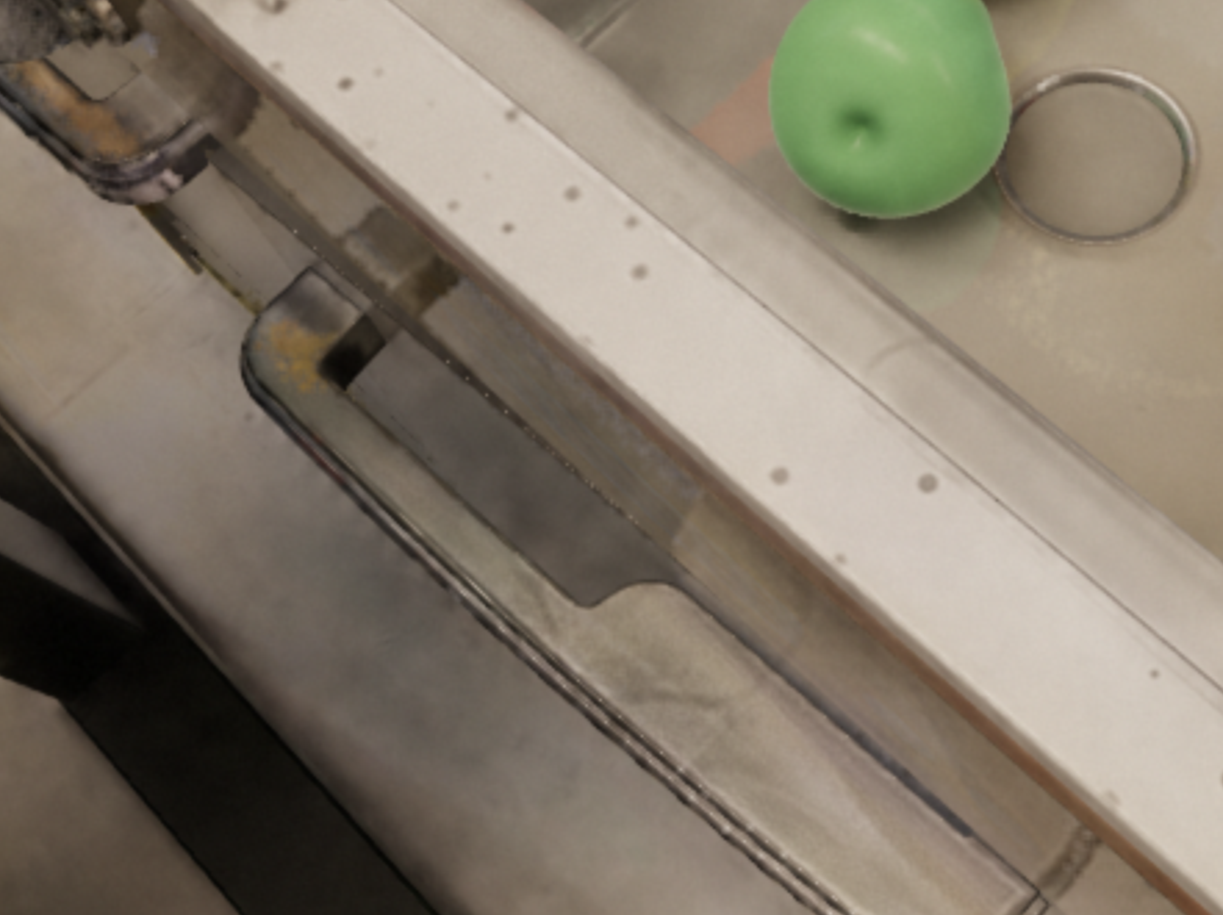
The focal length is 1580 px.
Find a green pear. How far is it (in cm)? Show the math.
Pixel: (919, 117)
Endpoints: (771, 126), (1000, 57)
Span in the image = √((1000 - 771)² + (126 - 57)²) = 239 px
True span ≈ 4.6 cm
Distance = focal length × true span / span in the image = 1580 × 4.6 / 239 = 30.4 cm
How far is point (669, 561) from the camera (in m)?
0.358
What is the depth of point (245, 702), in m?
0.769
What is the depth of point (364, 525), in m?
0.843
